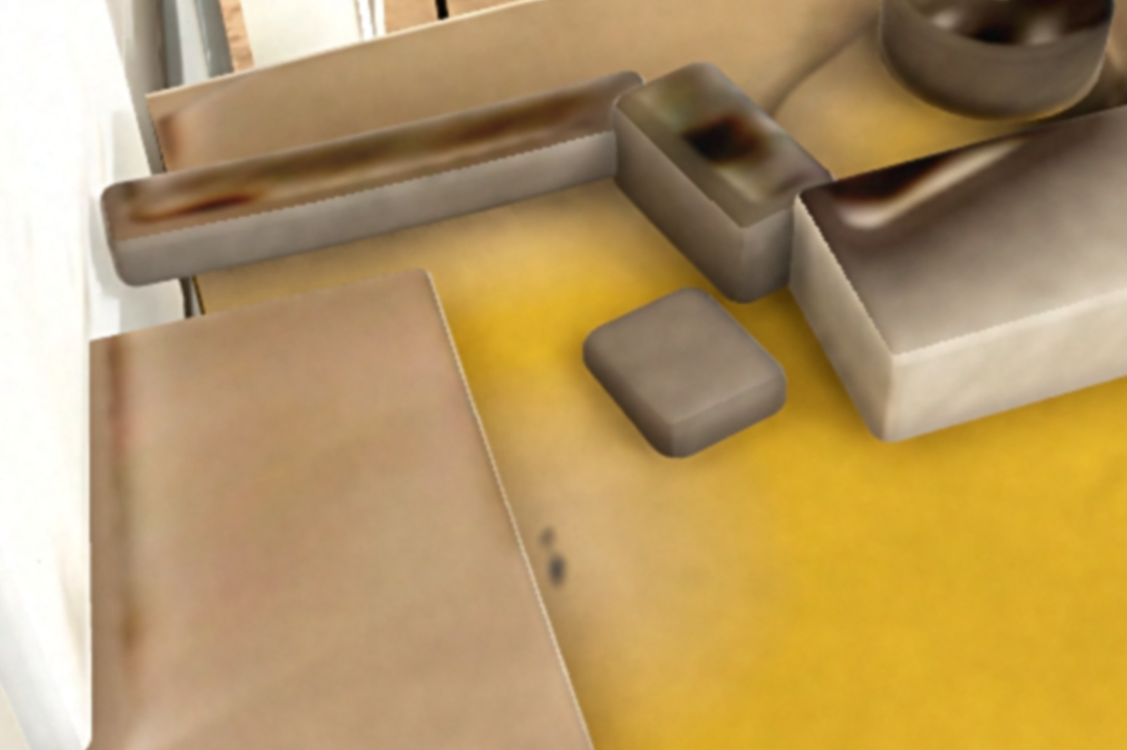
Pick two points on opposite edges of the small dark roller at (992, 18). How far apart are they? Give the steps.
Real size ~ 3.8 cm
Endpoints: (880, 6), (1108, 32)
Size in the image = sqrt((1108 - 880)**2 + (32 - 6)**2) = 229 px
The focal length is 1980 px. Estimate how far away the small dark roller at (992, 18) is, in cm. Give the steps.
Distance from the camera = focal length * real size / size in the image = 1980 * 3.8 / 229 = 32.9 cm
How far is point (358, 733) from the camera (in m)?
0.236
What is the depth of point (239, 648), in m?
0.243
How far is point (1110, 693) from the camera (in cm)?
25.2
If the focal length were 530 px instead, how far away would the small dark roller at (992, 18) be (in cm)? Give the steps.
Distance from the camera = focal length * real size / size in the image = 530 * 3.8 / 229 = 8.8 cm
